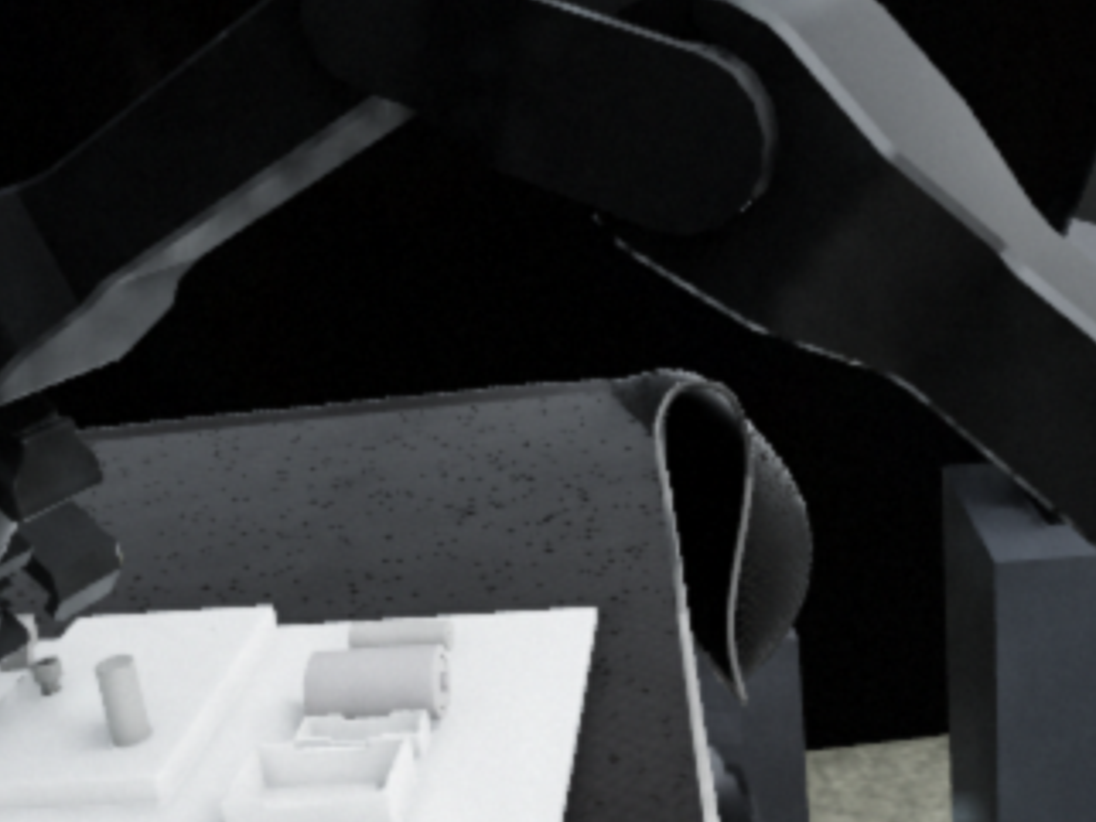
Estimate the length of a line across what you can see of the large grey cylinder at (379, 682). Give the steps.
Real size ≈ 6.3 cm
Edge pixels: (304, 682), (449, 682)
Size in pixels = 449 - 304 = 145 px
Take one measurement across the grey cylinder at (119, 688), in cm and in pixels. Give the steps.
Real size ≈ 4.0 cm
Edge pixels: (111, 655), (134, 746)
Size in pixels = √((134 - 111)² + (746 - 655)²) = 94 px
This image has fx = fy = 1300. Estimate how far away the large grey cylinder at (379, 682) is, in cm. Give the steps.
Depth = focal length · real size / size in pixels = 1300 · 6.3 / 145 = 56.5 cm
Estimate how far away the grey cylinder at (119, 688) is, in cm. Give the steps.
Depth = focal length · real size / size in pixels = 1300 · 4.0 / 94 = 55.3 cm
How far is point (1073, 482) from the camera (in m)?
0.256
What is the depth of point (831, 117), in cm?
23.8
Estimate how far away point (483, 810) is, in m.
0.509
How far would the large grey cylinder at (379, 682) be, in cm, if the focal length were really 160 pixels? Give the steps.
Depth = focal length · real size / size in pixels = 160 · 6.3 / 145 = 7.0 cm
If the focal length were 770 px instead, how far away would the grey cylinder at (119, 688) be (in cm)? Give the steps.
Depth = focal length · real size / size in pixels = 770 · 4.0 / 94 = 32.8 cm
